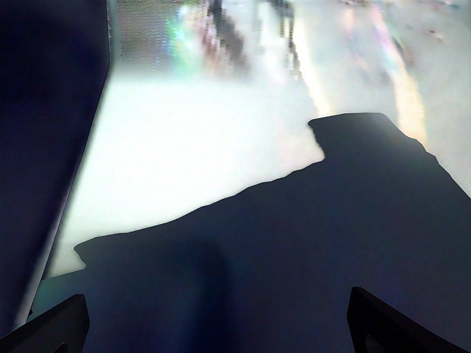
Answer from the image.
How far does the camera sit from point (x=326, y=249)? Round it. About 19 cm.
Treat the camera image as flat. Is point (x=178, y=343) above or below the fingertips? In the camera image, point (x=178, y=343) is below the fingertips.
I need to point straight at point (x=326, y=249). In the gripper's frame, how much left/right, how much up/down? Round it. It's 6 cm to the right and 3 cm down.
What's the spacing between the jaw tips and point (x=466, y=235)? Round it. I'd put it at 17 cm.
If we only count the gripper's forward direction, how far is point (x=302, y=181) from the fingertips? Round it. 12 cm.
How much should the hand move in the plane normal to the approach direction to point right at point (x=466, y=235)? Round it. In gripper coordinates, pointing the fingers straight at point (x=466, y=235) calls for a shift of 15 cm to the right and 3 cm down.
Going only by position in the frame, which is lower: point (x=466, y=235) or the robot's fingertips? The robot's fingertips are lower in the frame.
